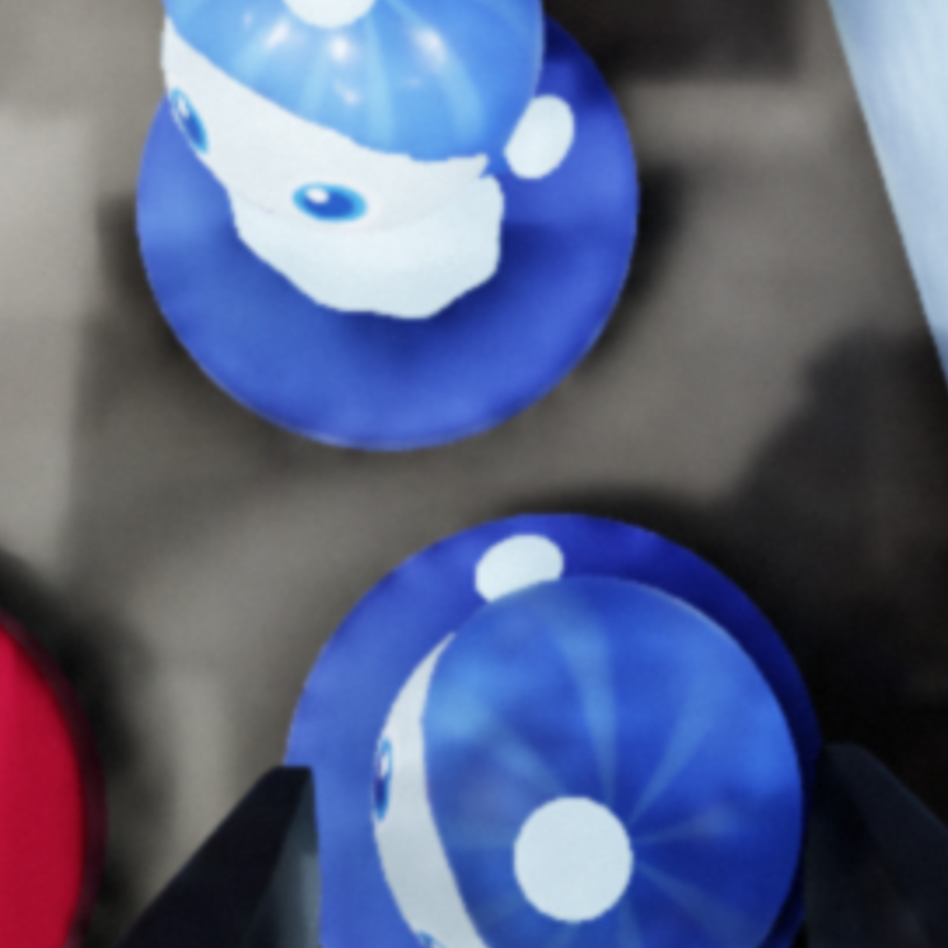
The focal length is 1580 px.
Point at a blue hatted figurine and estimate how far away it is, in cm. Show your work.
Location: (414, 253)
Edge pixels: (151, 122), (635, 170)
Apparent size = sqrt((635 - 151)^2 + (170 - 122)^2) = 486 px
Physical size: about 4.3 cm
Depth = focal length * physical size / apparent size = 1580 * 4.3 / 486 = 14.0 cm
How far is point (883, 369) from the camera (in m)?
0.144
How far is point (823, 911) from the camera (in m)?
0.106
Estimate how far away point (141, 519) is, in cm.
14.0
